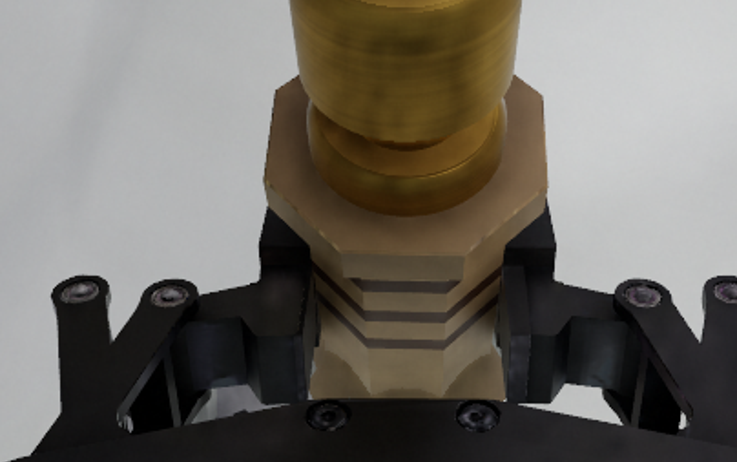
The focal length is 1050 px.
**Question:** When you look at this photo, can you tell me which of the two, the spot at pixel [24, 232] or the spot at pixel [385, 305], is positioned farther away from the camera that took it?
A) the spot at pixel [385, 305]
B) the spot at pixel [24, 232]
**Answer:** B)

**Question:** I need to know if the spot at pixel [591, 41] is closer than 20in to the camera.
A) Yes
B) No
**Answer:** A)

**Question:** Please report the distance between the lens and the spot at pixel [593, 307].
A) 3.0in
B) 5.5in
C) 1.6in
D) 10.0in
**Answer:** B)

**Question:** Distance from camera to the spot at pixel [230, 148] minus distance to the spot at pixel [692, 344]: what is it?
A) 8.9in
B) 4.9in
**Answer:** A)

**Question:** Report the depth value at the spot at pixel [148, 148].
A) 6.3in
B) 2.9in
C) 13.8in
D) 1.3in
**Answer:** C)

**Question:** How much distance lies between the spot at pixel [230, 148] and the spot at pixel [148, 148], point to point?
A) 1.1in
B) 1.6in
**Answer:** A)

